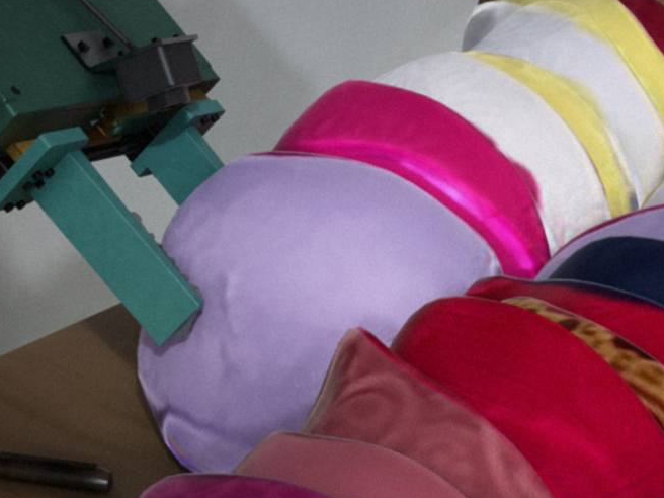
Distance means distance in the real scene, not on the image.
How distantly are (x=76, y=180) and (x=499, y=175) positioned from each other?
17.4 cm

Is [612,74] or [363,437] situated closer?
[363,437]

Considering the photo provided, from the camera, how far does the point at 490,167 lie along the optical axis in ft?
3.244

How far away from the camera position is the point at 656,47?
3.519 ft

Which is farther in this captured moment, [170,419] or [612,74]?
[612,74]

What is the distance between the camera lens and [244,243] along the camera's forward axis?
0.938 m

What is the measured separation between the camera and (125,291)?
0.924 meters

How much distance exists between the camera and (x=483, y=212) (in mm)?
980

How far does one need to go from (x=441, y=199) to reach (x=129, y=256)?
0.134 metres

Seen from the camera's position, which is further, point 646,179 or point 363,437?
point 646,179

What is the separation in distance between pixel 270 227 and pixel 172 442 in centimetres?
8.9

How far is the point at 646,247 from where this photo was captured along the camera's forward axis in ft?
2.888

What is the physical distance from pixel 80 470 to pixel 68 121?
13.3cm

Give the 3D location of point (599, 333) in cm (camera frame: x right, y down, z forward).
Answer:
(8.9, 2.8, 82.2)

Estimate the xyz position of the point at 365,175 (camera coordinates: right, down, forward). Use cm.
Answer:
(1.3, -2.8, 95.2)

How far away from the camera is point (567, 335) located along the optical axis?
2.651 ft

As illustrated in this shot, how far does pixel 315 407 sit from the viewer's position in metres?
0.841
